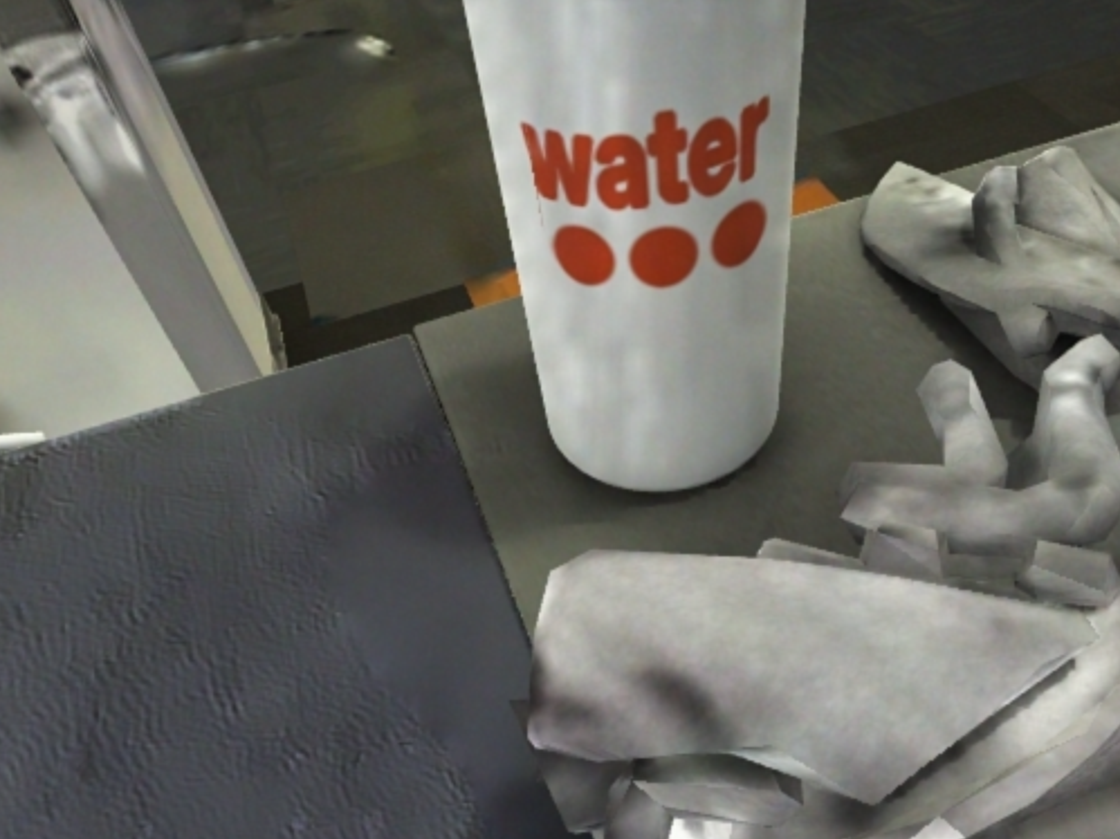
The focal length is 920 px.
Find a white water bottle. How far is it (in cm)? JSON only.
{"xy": [690, 128], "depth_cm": 23.1}
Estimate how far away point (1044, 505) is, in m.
0.199
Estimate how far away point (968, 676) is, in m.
0.169
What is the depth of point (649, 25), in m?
0.211
